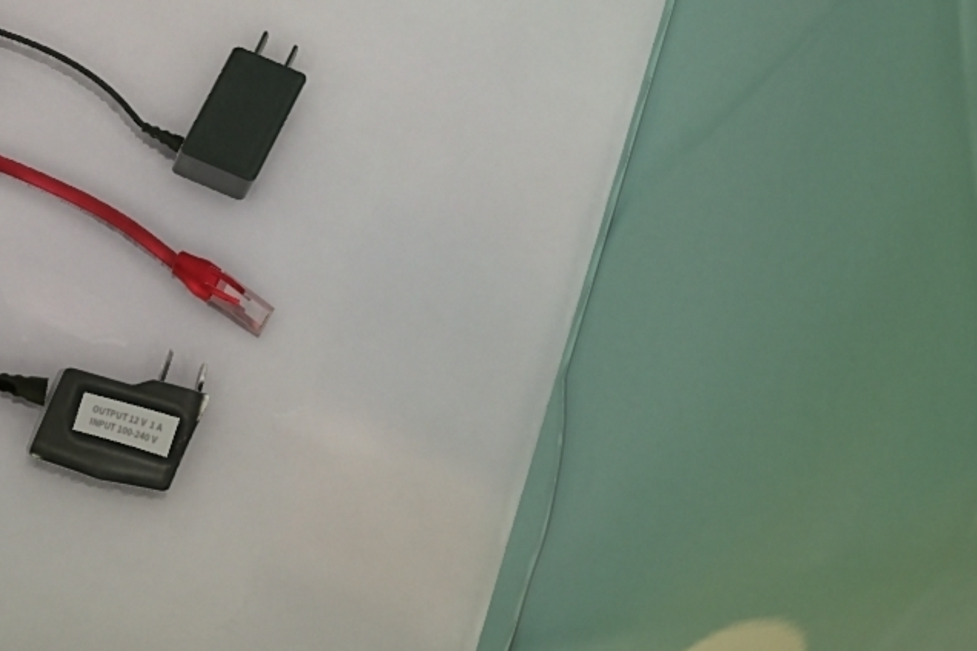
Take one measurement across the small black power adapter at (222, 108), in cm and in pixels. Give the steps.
Physical size ≈ 5.3 cm
Edge pixels: (187, 177), (251, 51)
Size in pixels = √((251 − 187)² + (177 − 51)²) = 141 px
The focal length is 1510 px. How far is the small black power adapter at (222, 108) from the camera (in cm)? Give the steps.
Distance = focal length × physical size ÷ size in pixels = 1510 × 5.3 ÷ 141 = 56.8 cm
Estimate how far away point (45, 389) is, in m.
0.524
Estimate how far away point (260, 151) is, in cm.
55.2
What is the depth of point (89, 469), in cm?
51.1
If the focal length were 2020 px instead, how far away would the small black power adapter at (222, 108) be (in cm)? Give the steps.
Distance = focal length × physical size ÷ size in pixels = 2020 × 5.3 ÷ 141 = 75.9 cm
